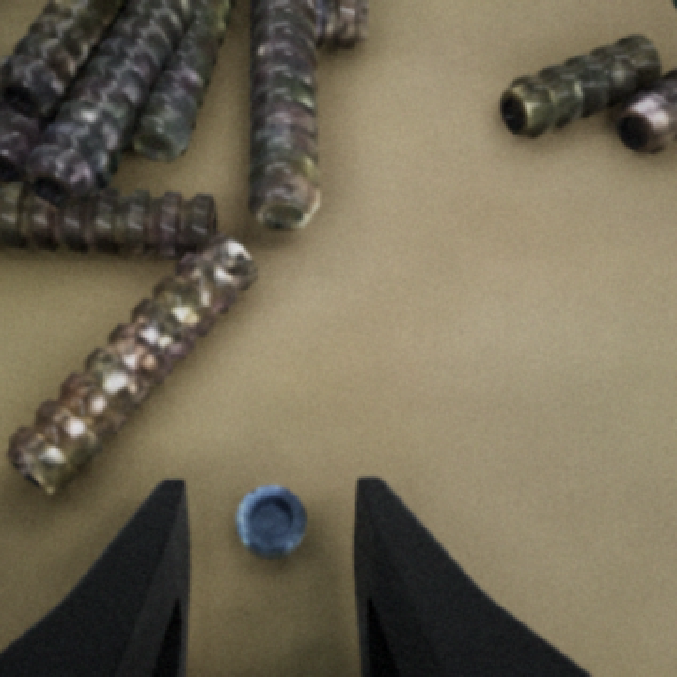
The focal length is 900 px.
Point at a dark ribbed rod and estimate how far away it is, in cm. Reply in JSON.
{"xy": [115, 96], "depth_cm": 15.2}
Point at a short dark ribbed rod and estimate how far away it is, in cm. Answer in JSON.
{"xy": [630, 62], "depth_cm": 16.8}
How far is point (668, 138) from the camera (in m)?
0.164
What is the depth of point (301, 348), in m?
0.150
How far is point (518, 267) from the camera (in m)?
0.158
